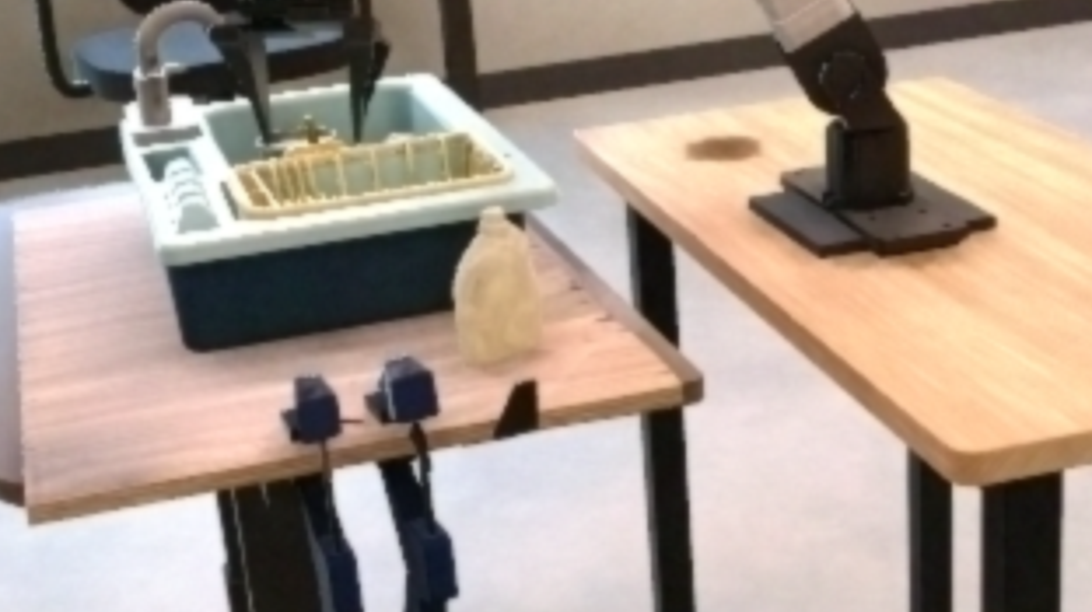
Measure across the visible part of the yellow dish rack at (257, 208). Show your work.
True span ~ 18.4 cm
Edge pixels: (234, 196), (499, 154)
Span in the image = sqrt((499 - 234)**2 + (196 - 154)**2) = 268 px
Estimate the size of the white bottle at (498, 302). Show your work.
True span ~ 9.6 cm
Edge pixels: (498, 207), (498, 360)
Span in the image = 360 - 207 = 153 px
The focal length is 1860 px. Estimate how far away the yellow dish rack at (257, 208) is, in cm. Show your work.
Distance from the camera = focal length * true span / span in the image = 1860 * 18.4 / 268 = 127.7 cm
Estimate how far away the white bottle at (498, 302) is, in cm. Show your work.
Distance from the camera = focal length * true span / span in the image = 1860 * 9.6 / 153 = 116.7 cm
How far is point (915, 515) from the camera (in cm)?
193.7
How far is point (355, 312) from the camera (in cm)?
123.3
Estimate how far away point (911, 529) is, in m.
1.95
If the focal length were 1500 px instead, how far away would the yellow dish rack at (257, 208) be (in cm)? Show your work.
Distance from the camera = focal length * true span / span in the image = 1500 * 18.4 / 268 = 103.0 cm
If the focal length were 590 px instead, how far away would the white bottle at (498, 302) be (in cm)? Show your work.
Distance from the camera = focal length * true span / span in the image = 590 * 9.6 / 153 = 37.0 cm
